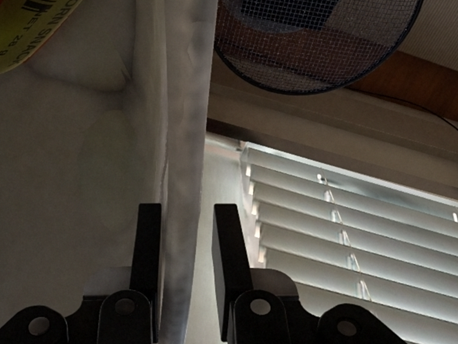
How far do I shift left or right to line up with the snack packet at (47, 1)? (Unit: inches) Count right as positive. -3.2
the point at (8, 42) less than 18 inches from the end effector fingertips Yes
Question for the scene: gripper goes 4 inches ahead in its facing direction — is the snack packet still beyond it? Yes
